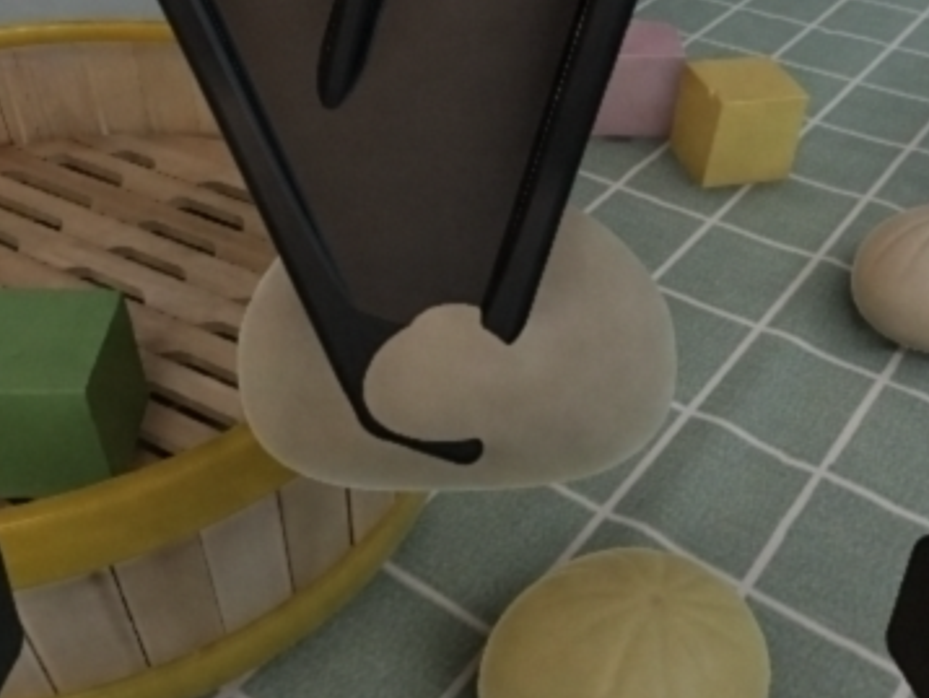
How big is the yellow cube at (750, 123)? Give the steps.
Actual size ≈ 4.7 cm
Opposite edges: (672, 123), (801, 123)
Size in pixels = 801 − 672 = 129 px
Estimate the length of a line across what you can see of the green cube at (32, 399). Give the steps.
Actual size ≈ 4.6 cm
Opposite edges: (32, 288), (32, 498)
Size in pixels = 498 − 288 = 210 px
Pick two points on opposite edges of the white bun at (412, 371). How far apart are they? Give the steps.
Actual size ≈ 4.7 cm
Opposite edges: (241, 403), (671, 323)
Size in pixels = √((671 − 241)² + (403 − 323)²) = 437 px
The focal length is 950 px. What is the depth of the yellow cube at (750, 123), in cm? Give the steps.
Distance from the camera = focal length × actual size ÷ size in pixels = 950 × 4.7 ÷ 129 = 34.6 cm
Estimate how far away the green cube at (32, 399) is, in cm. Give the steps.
Distance from the camera = focal length × actual size ÷ size in pixels = 950 × 4.6 ÷ 210 = 20.8 cm
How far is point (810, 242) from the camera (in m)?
0.328
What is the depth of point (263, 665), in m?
0.212
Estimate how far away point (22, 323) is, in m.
0.202
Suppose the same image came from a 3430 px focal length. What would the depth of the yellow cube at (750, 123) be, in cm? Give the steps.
Distance from the camera = focal length × actual size ÷ size in pixels = 3430 × 4.7 ÷ 129 = 125.0 cm
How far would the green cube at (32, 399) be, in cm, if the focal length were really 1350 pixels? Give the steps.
Distance from the camera = focal length × actual size ÷ size in pixels = 1350 × 4.6 ÷ 210 = 29.6 cm
